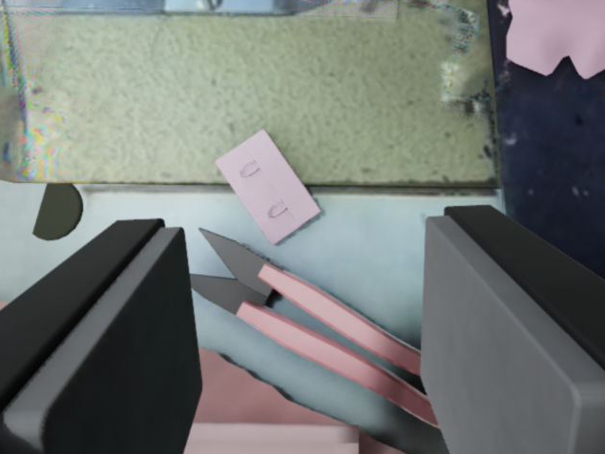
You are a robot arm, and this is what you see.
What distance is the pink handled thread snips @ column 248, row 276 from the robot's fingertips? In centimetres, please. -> Looks like 7.7 centimetres.
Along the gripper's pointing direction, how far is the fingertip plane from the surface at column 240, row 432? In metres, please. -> Something like 0.040 metres.
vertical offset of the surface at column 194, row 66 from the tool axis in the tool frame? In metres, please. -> The up/down offset of the surface at column 194, row 66 from the tool axis, in the end effector's frame, is 0.034 metres up.
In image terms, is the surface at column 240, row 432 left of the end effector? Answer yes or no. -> yes
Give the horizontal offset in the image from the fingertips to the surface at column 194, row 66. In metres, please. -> About 0.037 metres to the left, I think.
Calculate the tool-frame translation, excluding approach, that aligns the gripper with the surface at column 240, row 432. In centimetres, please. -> The sideways and vertical offset from the gripper's axis to the surface at column 240, row 432 is 1.8 centimetres to the left and 6.0 centimetres down.
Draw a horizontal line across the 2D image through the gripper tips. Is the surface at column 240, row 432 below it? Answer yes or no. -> Yes.
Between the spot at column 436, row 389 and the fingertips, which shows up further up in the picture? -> The fingertips are further up in the picture.
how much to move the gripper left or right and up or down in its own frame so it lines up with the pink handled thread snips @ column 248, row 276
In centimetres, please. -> Move the gripper 1.7 centimetres to the left and 2.9 centimetres down.
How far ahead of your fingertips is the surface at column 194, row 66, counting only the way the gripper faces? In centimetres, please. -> 10.3 centimetres forward.
